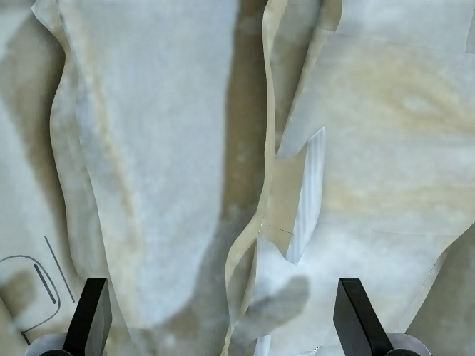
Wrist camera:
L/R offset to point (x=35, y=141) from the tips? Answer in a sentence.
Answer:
I'd say 90 millimetres to the left.
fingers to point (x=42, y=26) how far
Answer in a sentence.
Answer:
It measures 138 millimetres.
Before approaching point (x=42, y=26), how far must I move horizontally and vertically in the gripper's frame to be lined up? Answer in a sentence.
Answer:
You'd move 80 millimetres to the left and 90 millimetres up.
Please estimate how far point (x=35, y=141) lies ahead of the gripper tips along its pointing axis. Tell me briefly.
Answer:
62 millimetres ahead.
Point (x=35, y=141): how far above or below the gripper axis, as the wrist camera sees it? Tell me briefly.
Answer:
37 millimetres up relative to the gripper axis.
